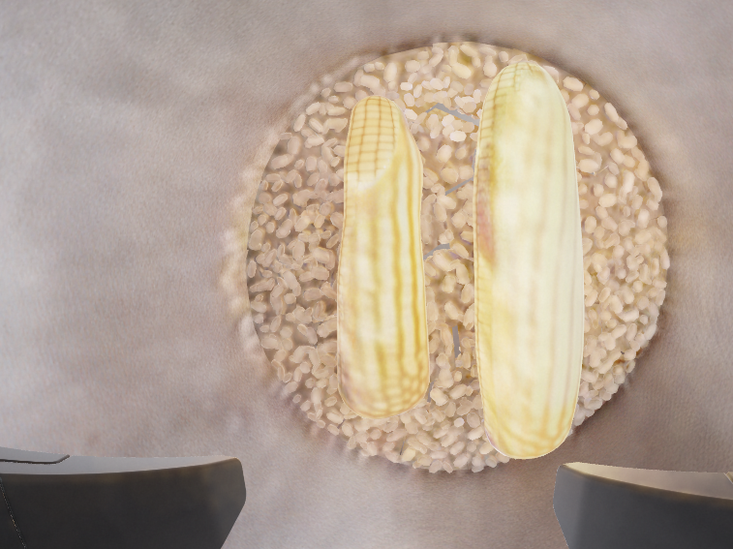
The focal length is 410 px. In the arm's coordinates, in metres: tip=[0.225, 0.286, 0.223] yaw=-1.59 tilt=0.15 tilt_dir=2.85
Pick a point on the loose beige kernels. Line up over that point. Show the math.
Loose beige kernels: pixel (297, 161)
Spot straight below the gripper: (422, 313)
Offset right in the picture ≈ -0.075 m
Offset up in the picture ≈ 0.079 m
Picture right, in the arm's axes = (cos(yaw), sin(yaw)) = (cos(-1.59), sin(-1.59)) = (-0.019, -1.000)
Picture up, in the arm's axes = (-sin(yaw), cos(yaw)) = (1.000, -0.019)
Move = offset right × picture right + offset up × picture up = -0.075 × (-0.019, -1.000) + 0.079 × (1.000, -0.019) = (0.080, 0.073) m
Target = tip + move = (0.225, 0.286) + (0.080, 0.073) = (0.305, 0.359) m
Distance to move = √(0.080² + 0.073²) = 0.108 m
Lined up to begin with (within 0.02 m)? 0.108 ≥ 0.02, so no
